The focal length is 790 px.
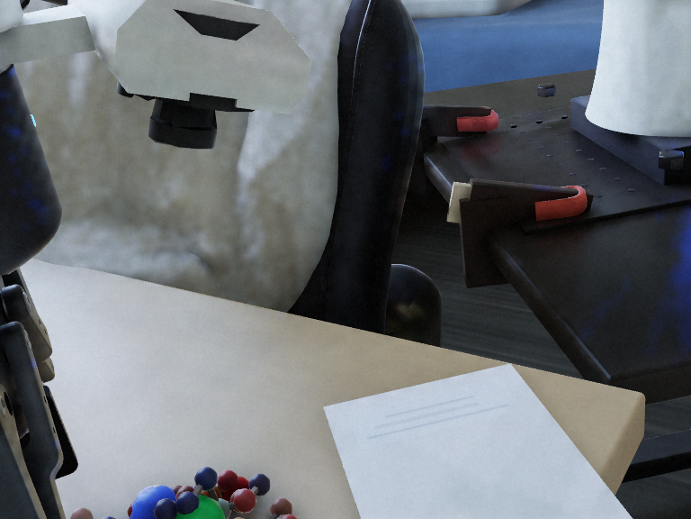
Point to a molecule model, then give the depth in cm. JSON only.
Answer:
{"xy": [240, 492], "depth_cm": 29.5}

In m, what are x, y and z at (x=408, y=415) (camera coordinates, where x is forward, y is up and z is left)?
(0.347, -0.069, -0.028)

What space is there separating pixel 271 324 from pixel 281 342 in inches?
0.87

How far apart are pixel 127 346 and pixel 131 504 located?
14.7 centimetres

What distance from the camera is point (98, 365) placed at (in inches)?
16.89

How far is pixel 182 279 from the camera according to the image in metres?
0.545

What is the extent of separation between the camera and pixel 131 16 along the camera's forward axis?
0.163 meters

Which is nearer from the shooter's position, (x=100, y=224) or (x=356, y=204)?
(x=356, y=204)

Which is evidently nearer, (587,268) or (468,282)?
(587,268)

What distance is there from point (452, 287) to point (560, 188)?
1.505m

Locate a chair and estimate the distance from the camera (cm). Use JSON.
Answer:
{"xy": [372, 116], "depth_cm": 47.5}

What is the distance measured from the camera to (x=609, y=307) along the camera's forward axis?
0.449m

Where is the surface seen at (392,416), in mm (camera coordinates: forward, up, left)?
(348, -69, -21)

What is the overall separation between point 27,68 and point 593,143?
0.466 meters

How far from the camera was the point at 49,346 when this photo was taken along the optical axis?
268 mm

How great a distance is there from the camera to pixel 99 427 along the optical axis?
376mm

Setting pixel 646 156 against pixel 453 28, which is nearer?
pixel 646 156

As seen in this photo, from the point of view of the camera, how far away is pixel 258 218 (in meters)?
0.497

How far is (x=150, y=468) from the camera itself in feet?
1.124
